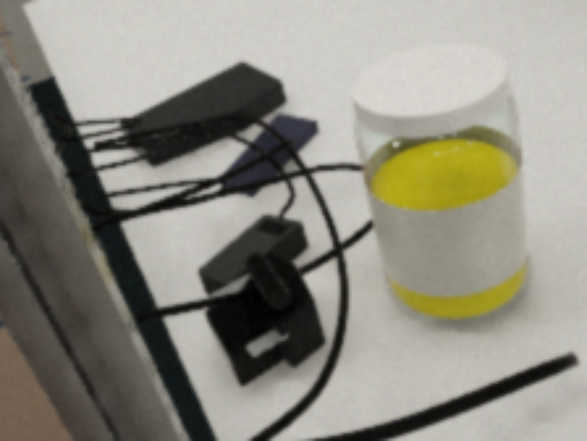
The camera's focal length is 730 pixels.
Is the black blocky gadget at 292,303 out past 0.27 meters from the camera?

yep

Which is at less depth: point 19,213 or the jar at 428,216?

point 19,213

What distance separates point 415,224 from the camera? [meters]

0.461

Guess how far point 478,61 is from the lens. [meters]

0.453

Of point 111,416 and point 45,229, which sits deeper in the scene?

point 111,416

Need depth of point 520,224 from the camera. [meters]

0.480

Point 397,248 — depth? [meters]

0.486

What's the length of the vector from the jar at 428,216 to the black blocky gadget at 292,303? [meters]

0.115

